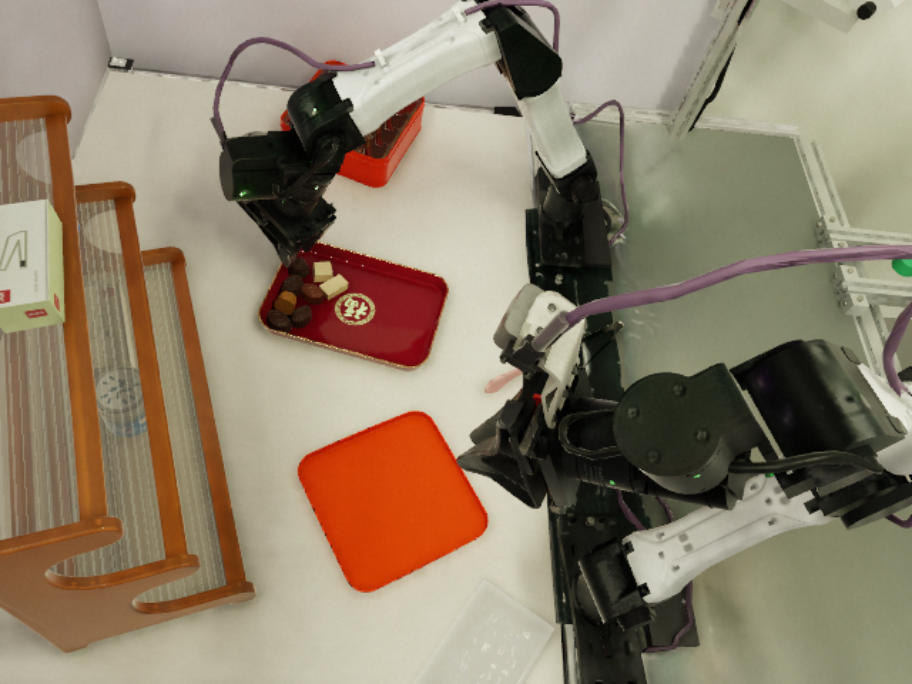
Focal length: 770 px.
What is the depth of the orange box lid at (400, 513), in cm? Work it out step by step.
True size ~ 19.0 cm
Endpoints: (359, 432), (426, 565)
Size in pixels = sqrt((426 - 359)**2 + (565 - 432)**2) = 149 px
Distance = focal length * true size / size in pixels = 770 * 19.0 / 149 = 98.2 cm
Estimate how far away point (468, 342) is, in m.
1.089
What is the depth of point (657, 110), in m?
1.441
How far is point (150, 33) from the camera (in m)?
1.271
